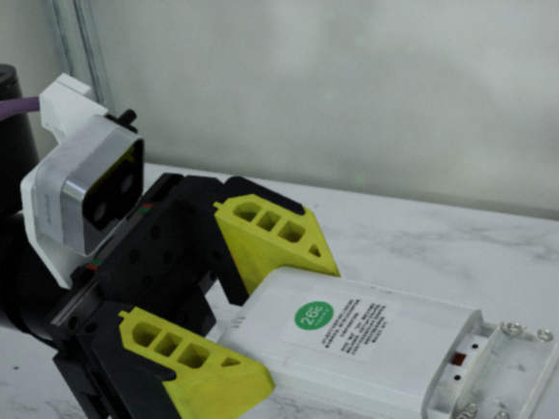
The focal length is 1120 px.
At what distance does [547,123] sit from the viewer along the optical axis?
82.6 cm

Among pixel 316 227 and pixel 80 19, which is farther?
pixel 80 19

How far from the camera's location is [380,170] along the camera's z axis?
0.945 m

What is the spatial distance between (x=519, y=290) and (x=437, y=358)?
1.114ft

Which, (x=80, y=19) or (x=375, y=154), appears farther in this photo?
(x=80, y=19)

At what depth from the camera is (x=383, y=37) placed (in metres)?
0.886

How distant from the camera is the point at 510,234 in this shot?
2.663ft

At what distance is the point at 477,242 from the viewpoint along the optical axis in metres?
0.808

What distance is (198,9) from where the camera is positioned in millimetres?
1000

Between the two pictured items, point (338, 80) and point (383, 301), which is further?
point (338, 80)

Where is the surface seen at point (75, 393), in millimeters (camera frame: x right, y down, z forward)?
(-89, 80, 487)

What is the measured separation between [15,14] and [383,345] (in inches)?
29.25

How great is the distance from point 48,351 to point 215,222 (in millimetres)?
316

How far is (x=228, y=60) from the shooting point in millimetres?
1003

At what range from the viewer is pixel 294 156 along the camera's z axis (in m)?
1.002

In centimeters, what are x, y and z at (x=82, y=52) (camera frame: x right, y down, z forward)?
(-19.1, -15.2, 109.0)

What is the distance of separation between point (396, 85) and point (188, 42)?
0.736 feet
